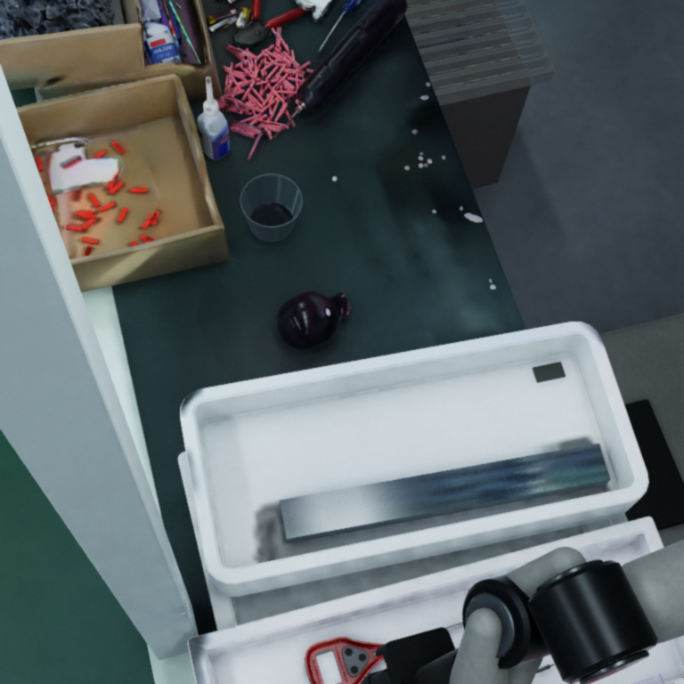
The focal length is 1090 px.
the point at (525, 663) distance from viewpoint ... 73.3 cm
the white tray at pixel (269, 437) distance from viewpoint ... 97.4 cm
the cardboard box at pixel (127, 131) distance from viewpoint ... 120.2 cm
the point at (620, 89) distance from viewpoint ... 220.1 cm
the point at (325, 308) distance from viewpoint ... 107.6 cm
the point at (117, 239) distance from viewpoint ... 114.7 cm
